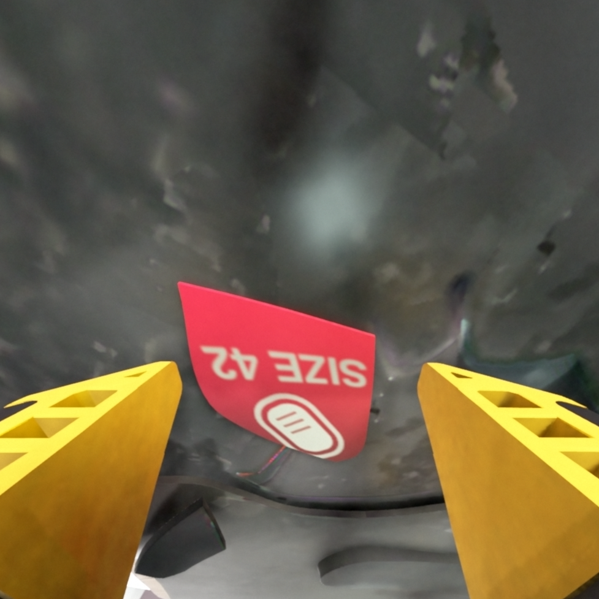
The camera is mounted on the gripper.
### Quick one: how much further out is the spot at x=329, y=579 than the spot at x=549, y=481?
around 138 millimetres

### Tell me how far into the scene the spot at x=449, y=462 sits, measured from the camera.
around 74 millimetres

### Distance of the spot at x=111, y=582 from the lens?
around 61 millimetres

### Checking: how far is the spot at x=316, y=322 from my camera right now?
around 94 millimetres

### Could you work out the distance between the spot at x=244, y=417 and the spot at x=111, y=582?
around 61 millimetres

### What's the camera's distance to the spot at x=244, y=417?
around 118 millimetres

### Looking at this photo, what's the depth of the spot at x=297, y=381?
around 108 millimetres

